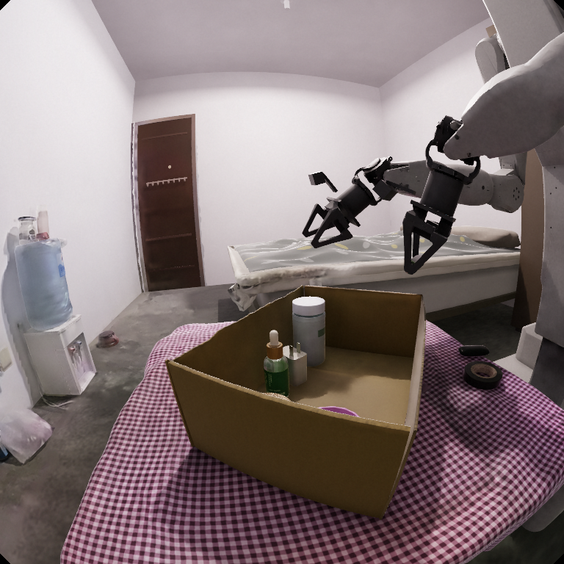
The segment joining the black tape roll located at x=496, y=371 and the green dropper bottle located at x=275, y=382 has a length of 32.2cm.
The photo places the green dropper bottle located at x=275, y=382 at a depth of 31.3cm.
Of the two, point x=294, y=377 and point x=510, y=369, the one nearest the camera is point x=294, y=377.
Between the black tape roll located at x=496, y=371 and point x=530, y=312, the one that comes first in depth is the black tape roll located at x=496, y=371.
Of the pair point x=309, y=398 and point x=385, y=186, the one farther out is point x=385, y=186.
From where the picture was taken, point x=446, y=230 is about 34.3cm away.
